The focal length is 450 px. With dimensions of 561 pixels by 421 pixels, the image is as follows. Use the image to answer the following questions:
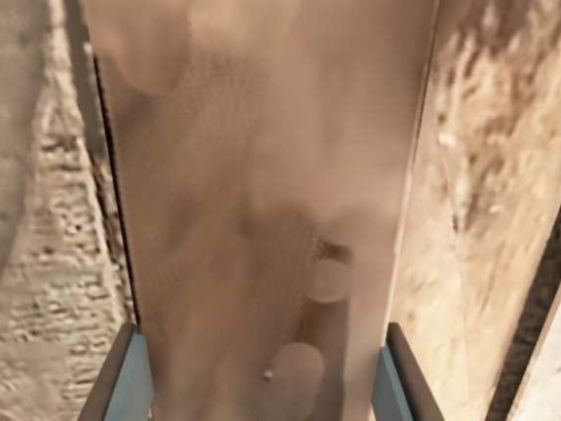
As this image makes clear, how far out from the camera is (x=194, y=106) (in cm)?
8.6

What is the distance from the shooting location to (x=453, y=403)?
0.179 meters

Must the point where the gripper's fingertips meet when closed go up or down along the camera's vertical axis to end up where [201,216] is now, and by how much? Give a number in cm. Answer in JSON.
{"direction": "up", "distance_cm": 3.8}

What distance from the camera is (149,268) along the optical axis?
104 millimetres

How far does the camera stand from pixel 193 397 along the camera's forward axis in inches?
4.92

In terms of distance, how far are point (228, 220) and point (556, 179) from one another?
0.341 feet

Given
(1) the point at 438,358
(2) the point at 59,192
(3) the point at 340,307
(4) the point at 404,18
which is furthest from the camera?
(1) the point at 438,358

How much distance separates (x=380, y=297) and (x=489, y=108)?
0.190 feet

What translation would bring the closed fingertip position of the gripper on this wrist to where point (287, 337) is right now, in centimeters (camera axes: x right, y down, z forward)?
(0.7, -0.7, -1.0)

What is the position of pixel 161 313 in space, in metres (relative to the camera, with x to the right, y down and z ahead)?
(-0.030, 0.025, 0.111)

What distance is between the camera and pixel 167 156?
0.091 meters

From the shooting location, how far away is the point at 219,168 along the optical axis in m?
0.092

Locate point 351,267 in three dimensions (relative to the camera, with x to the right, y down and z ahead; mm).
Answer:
(16, 13, 103)

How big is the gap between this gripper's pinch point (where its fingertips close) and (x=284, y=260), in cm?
3.6

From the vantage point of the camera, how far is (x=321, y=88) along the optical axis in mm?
84

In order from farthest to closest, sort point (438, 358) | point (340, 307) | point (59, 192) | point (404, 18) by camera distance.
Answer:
point (438, 358)
point (59, 192)
point (340, 307)
point (404, 18)

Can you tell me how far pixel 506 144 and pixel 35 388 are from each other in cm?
18.7

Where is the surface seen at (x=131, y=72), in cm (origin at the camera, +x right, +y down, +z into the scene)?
(-2.8, -2.6, 8.3)

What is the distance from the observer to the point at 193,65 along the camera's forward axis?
0.082m

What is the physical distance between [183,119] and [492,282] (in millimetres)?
117

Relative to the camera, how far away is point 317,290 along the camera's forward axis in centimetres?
10.6

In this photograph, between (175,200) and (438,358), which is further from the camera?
(438,358)

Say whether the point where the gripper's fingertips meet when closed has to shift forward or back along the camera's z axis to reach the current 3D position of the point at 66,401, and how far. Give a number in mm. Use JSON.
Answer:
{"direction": "forward", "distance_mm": 55}

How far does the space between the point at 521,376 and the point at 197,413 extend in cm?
14.0

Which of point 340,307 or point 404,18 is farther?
point 340,307

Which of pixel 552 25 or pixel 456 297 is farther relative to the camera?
pixel 456 297
